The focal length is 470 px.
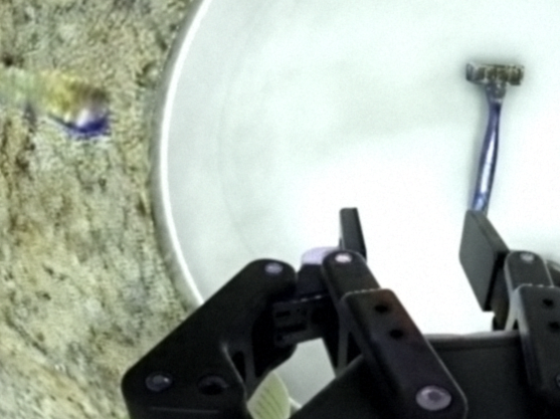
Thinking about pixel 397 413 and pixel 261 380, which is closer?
pixel 397 413

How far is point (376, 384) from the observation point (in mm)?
83

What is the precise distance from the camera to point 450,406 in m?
0.068

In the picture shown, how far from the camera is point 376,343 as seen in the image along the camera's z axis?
0.085 meters

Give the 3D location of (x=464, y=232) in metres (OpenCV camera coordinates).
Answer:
(0.067, 0.009, 0.163)

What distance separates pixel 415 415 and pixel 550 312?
0.141 feet

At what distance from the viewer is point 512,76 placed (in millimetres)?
261

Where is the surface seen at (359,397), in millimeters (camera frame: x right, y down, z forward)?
(14, 34, 80)

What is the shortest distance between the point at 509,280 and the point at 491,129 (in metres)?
0.184

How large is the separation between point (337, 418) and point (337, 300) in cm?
3.6

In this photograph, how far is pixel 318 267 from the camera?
5.21 inches

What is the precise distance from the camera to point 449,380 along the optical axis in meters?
0.074

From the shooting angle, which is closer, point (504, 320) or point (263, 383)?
point (504, 320)

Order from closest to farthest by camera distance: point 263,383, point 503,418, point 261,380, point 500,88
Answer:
1. point 503,418
2. point 261,380
3. point 263,383
4. point 500,88

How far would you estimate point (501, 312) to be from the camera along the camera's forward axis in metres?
0.126

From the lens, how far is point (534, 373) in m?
0.074
